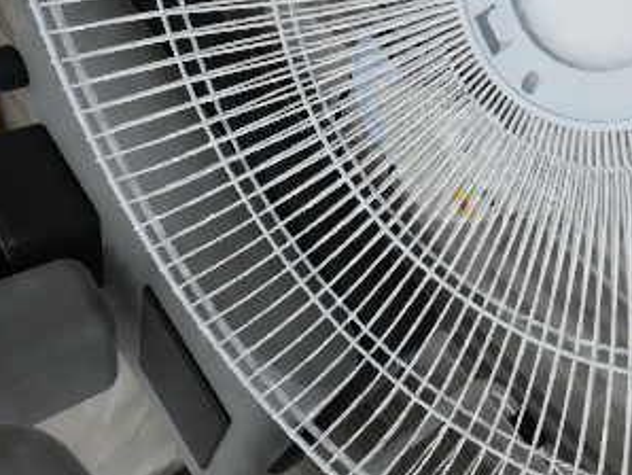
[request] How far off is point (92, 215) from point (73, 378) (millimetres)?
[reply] Approx. 157mm
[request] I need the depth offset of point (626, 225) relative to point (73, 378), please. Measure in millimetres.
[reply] Approx. -400mm
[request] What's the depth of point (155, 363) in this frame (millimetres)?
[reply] Approx. 657mm
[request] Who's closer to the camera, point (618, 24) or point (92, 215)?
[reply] Point (618, 24)
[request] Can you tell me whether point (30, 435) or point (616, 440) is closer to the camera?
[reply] Point (30, 435)
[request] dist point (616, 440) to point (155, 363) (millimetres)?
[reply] Approx. 452mm
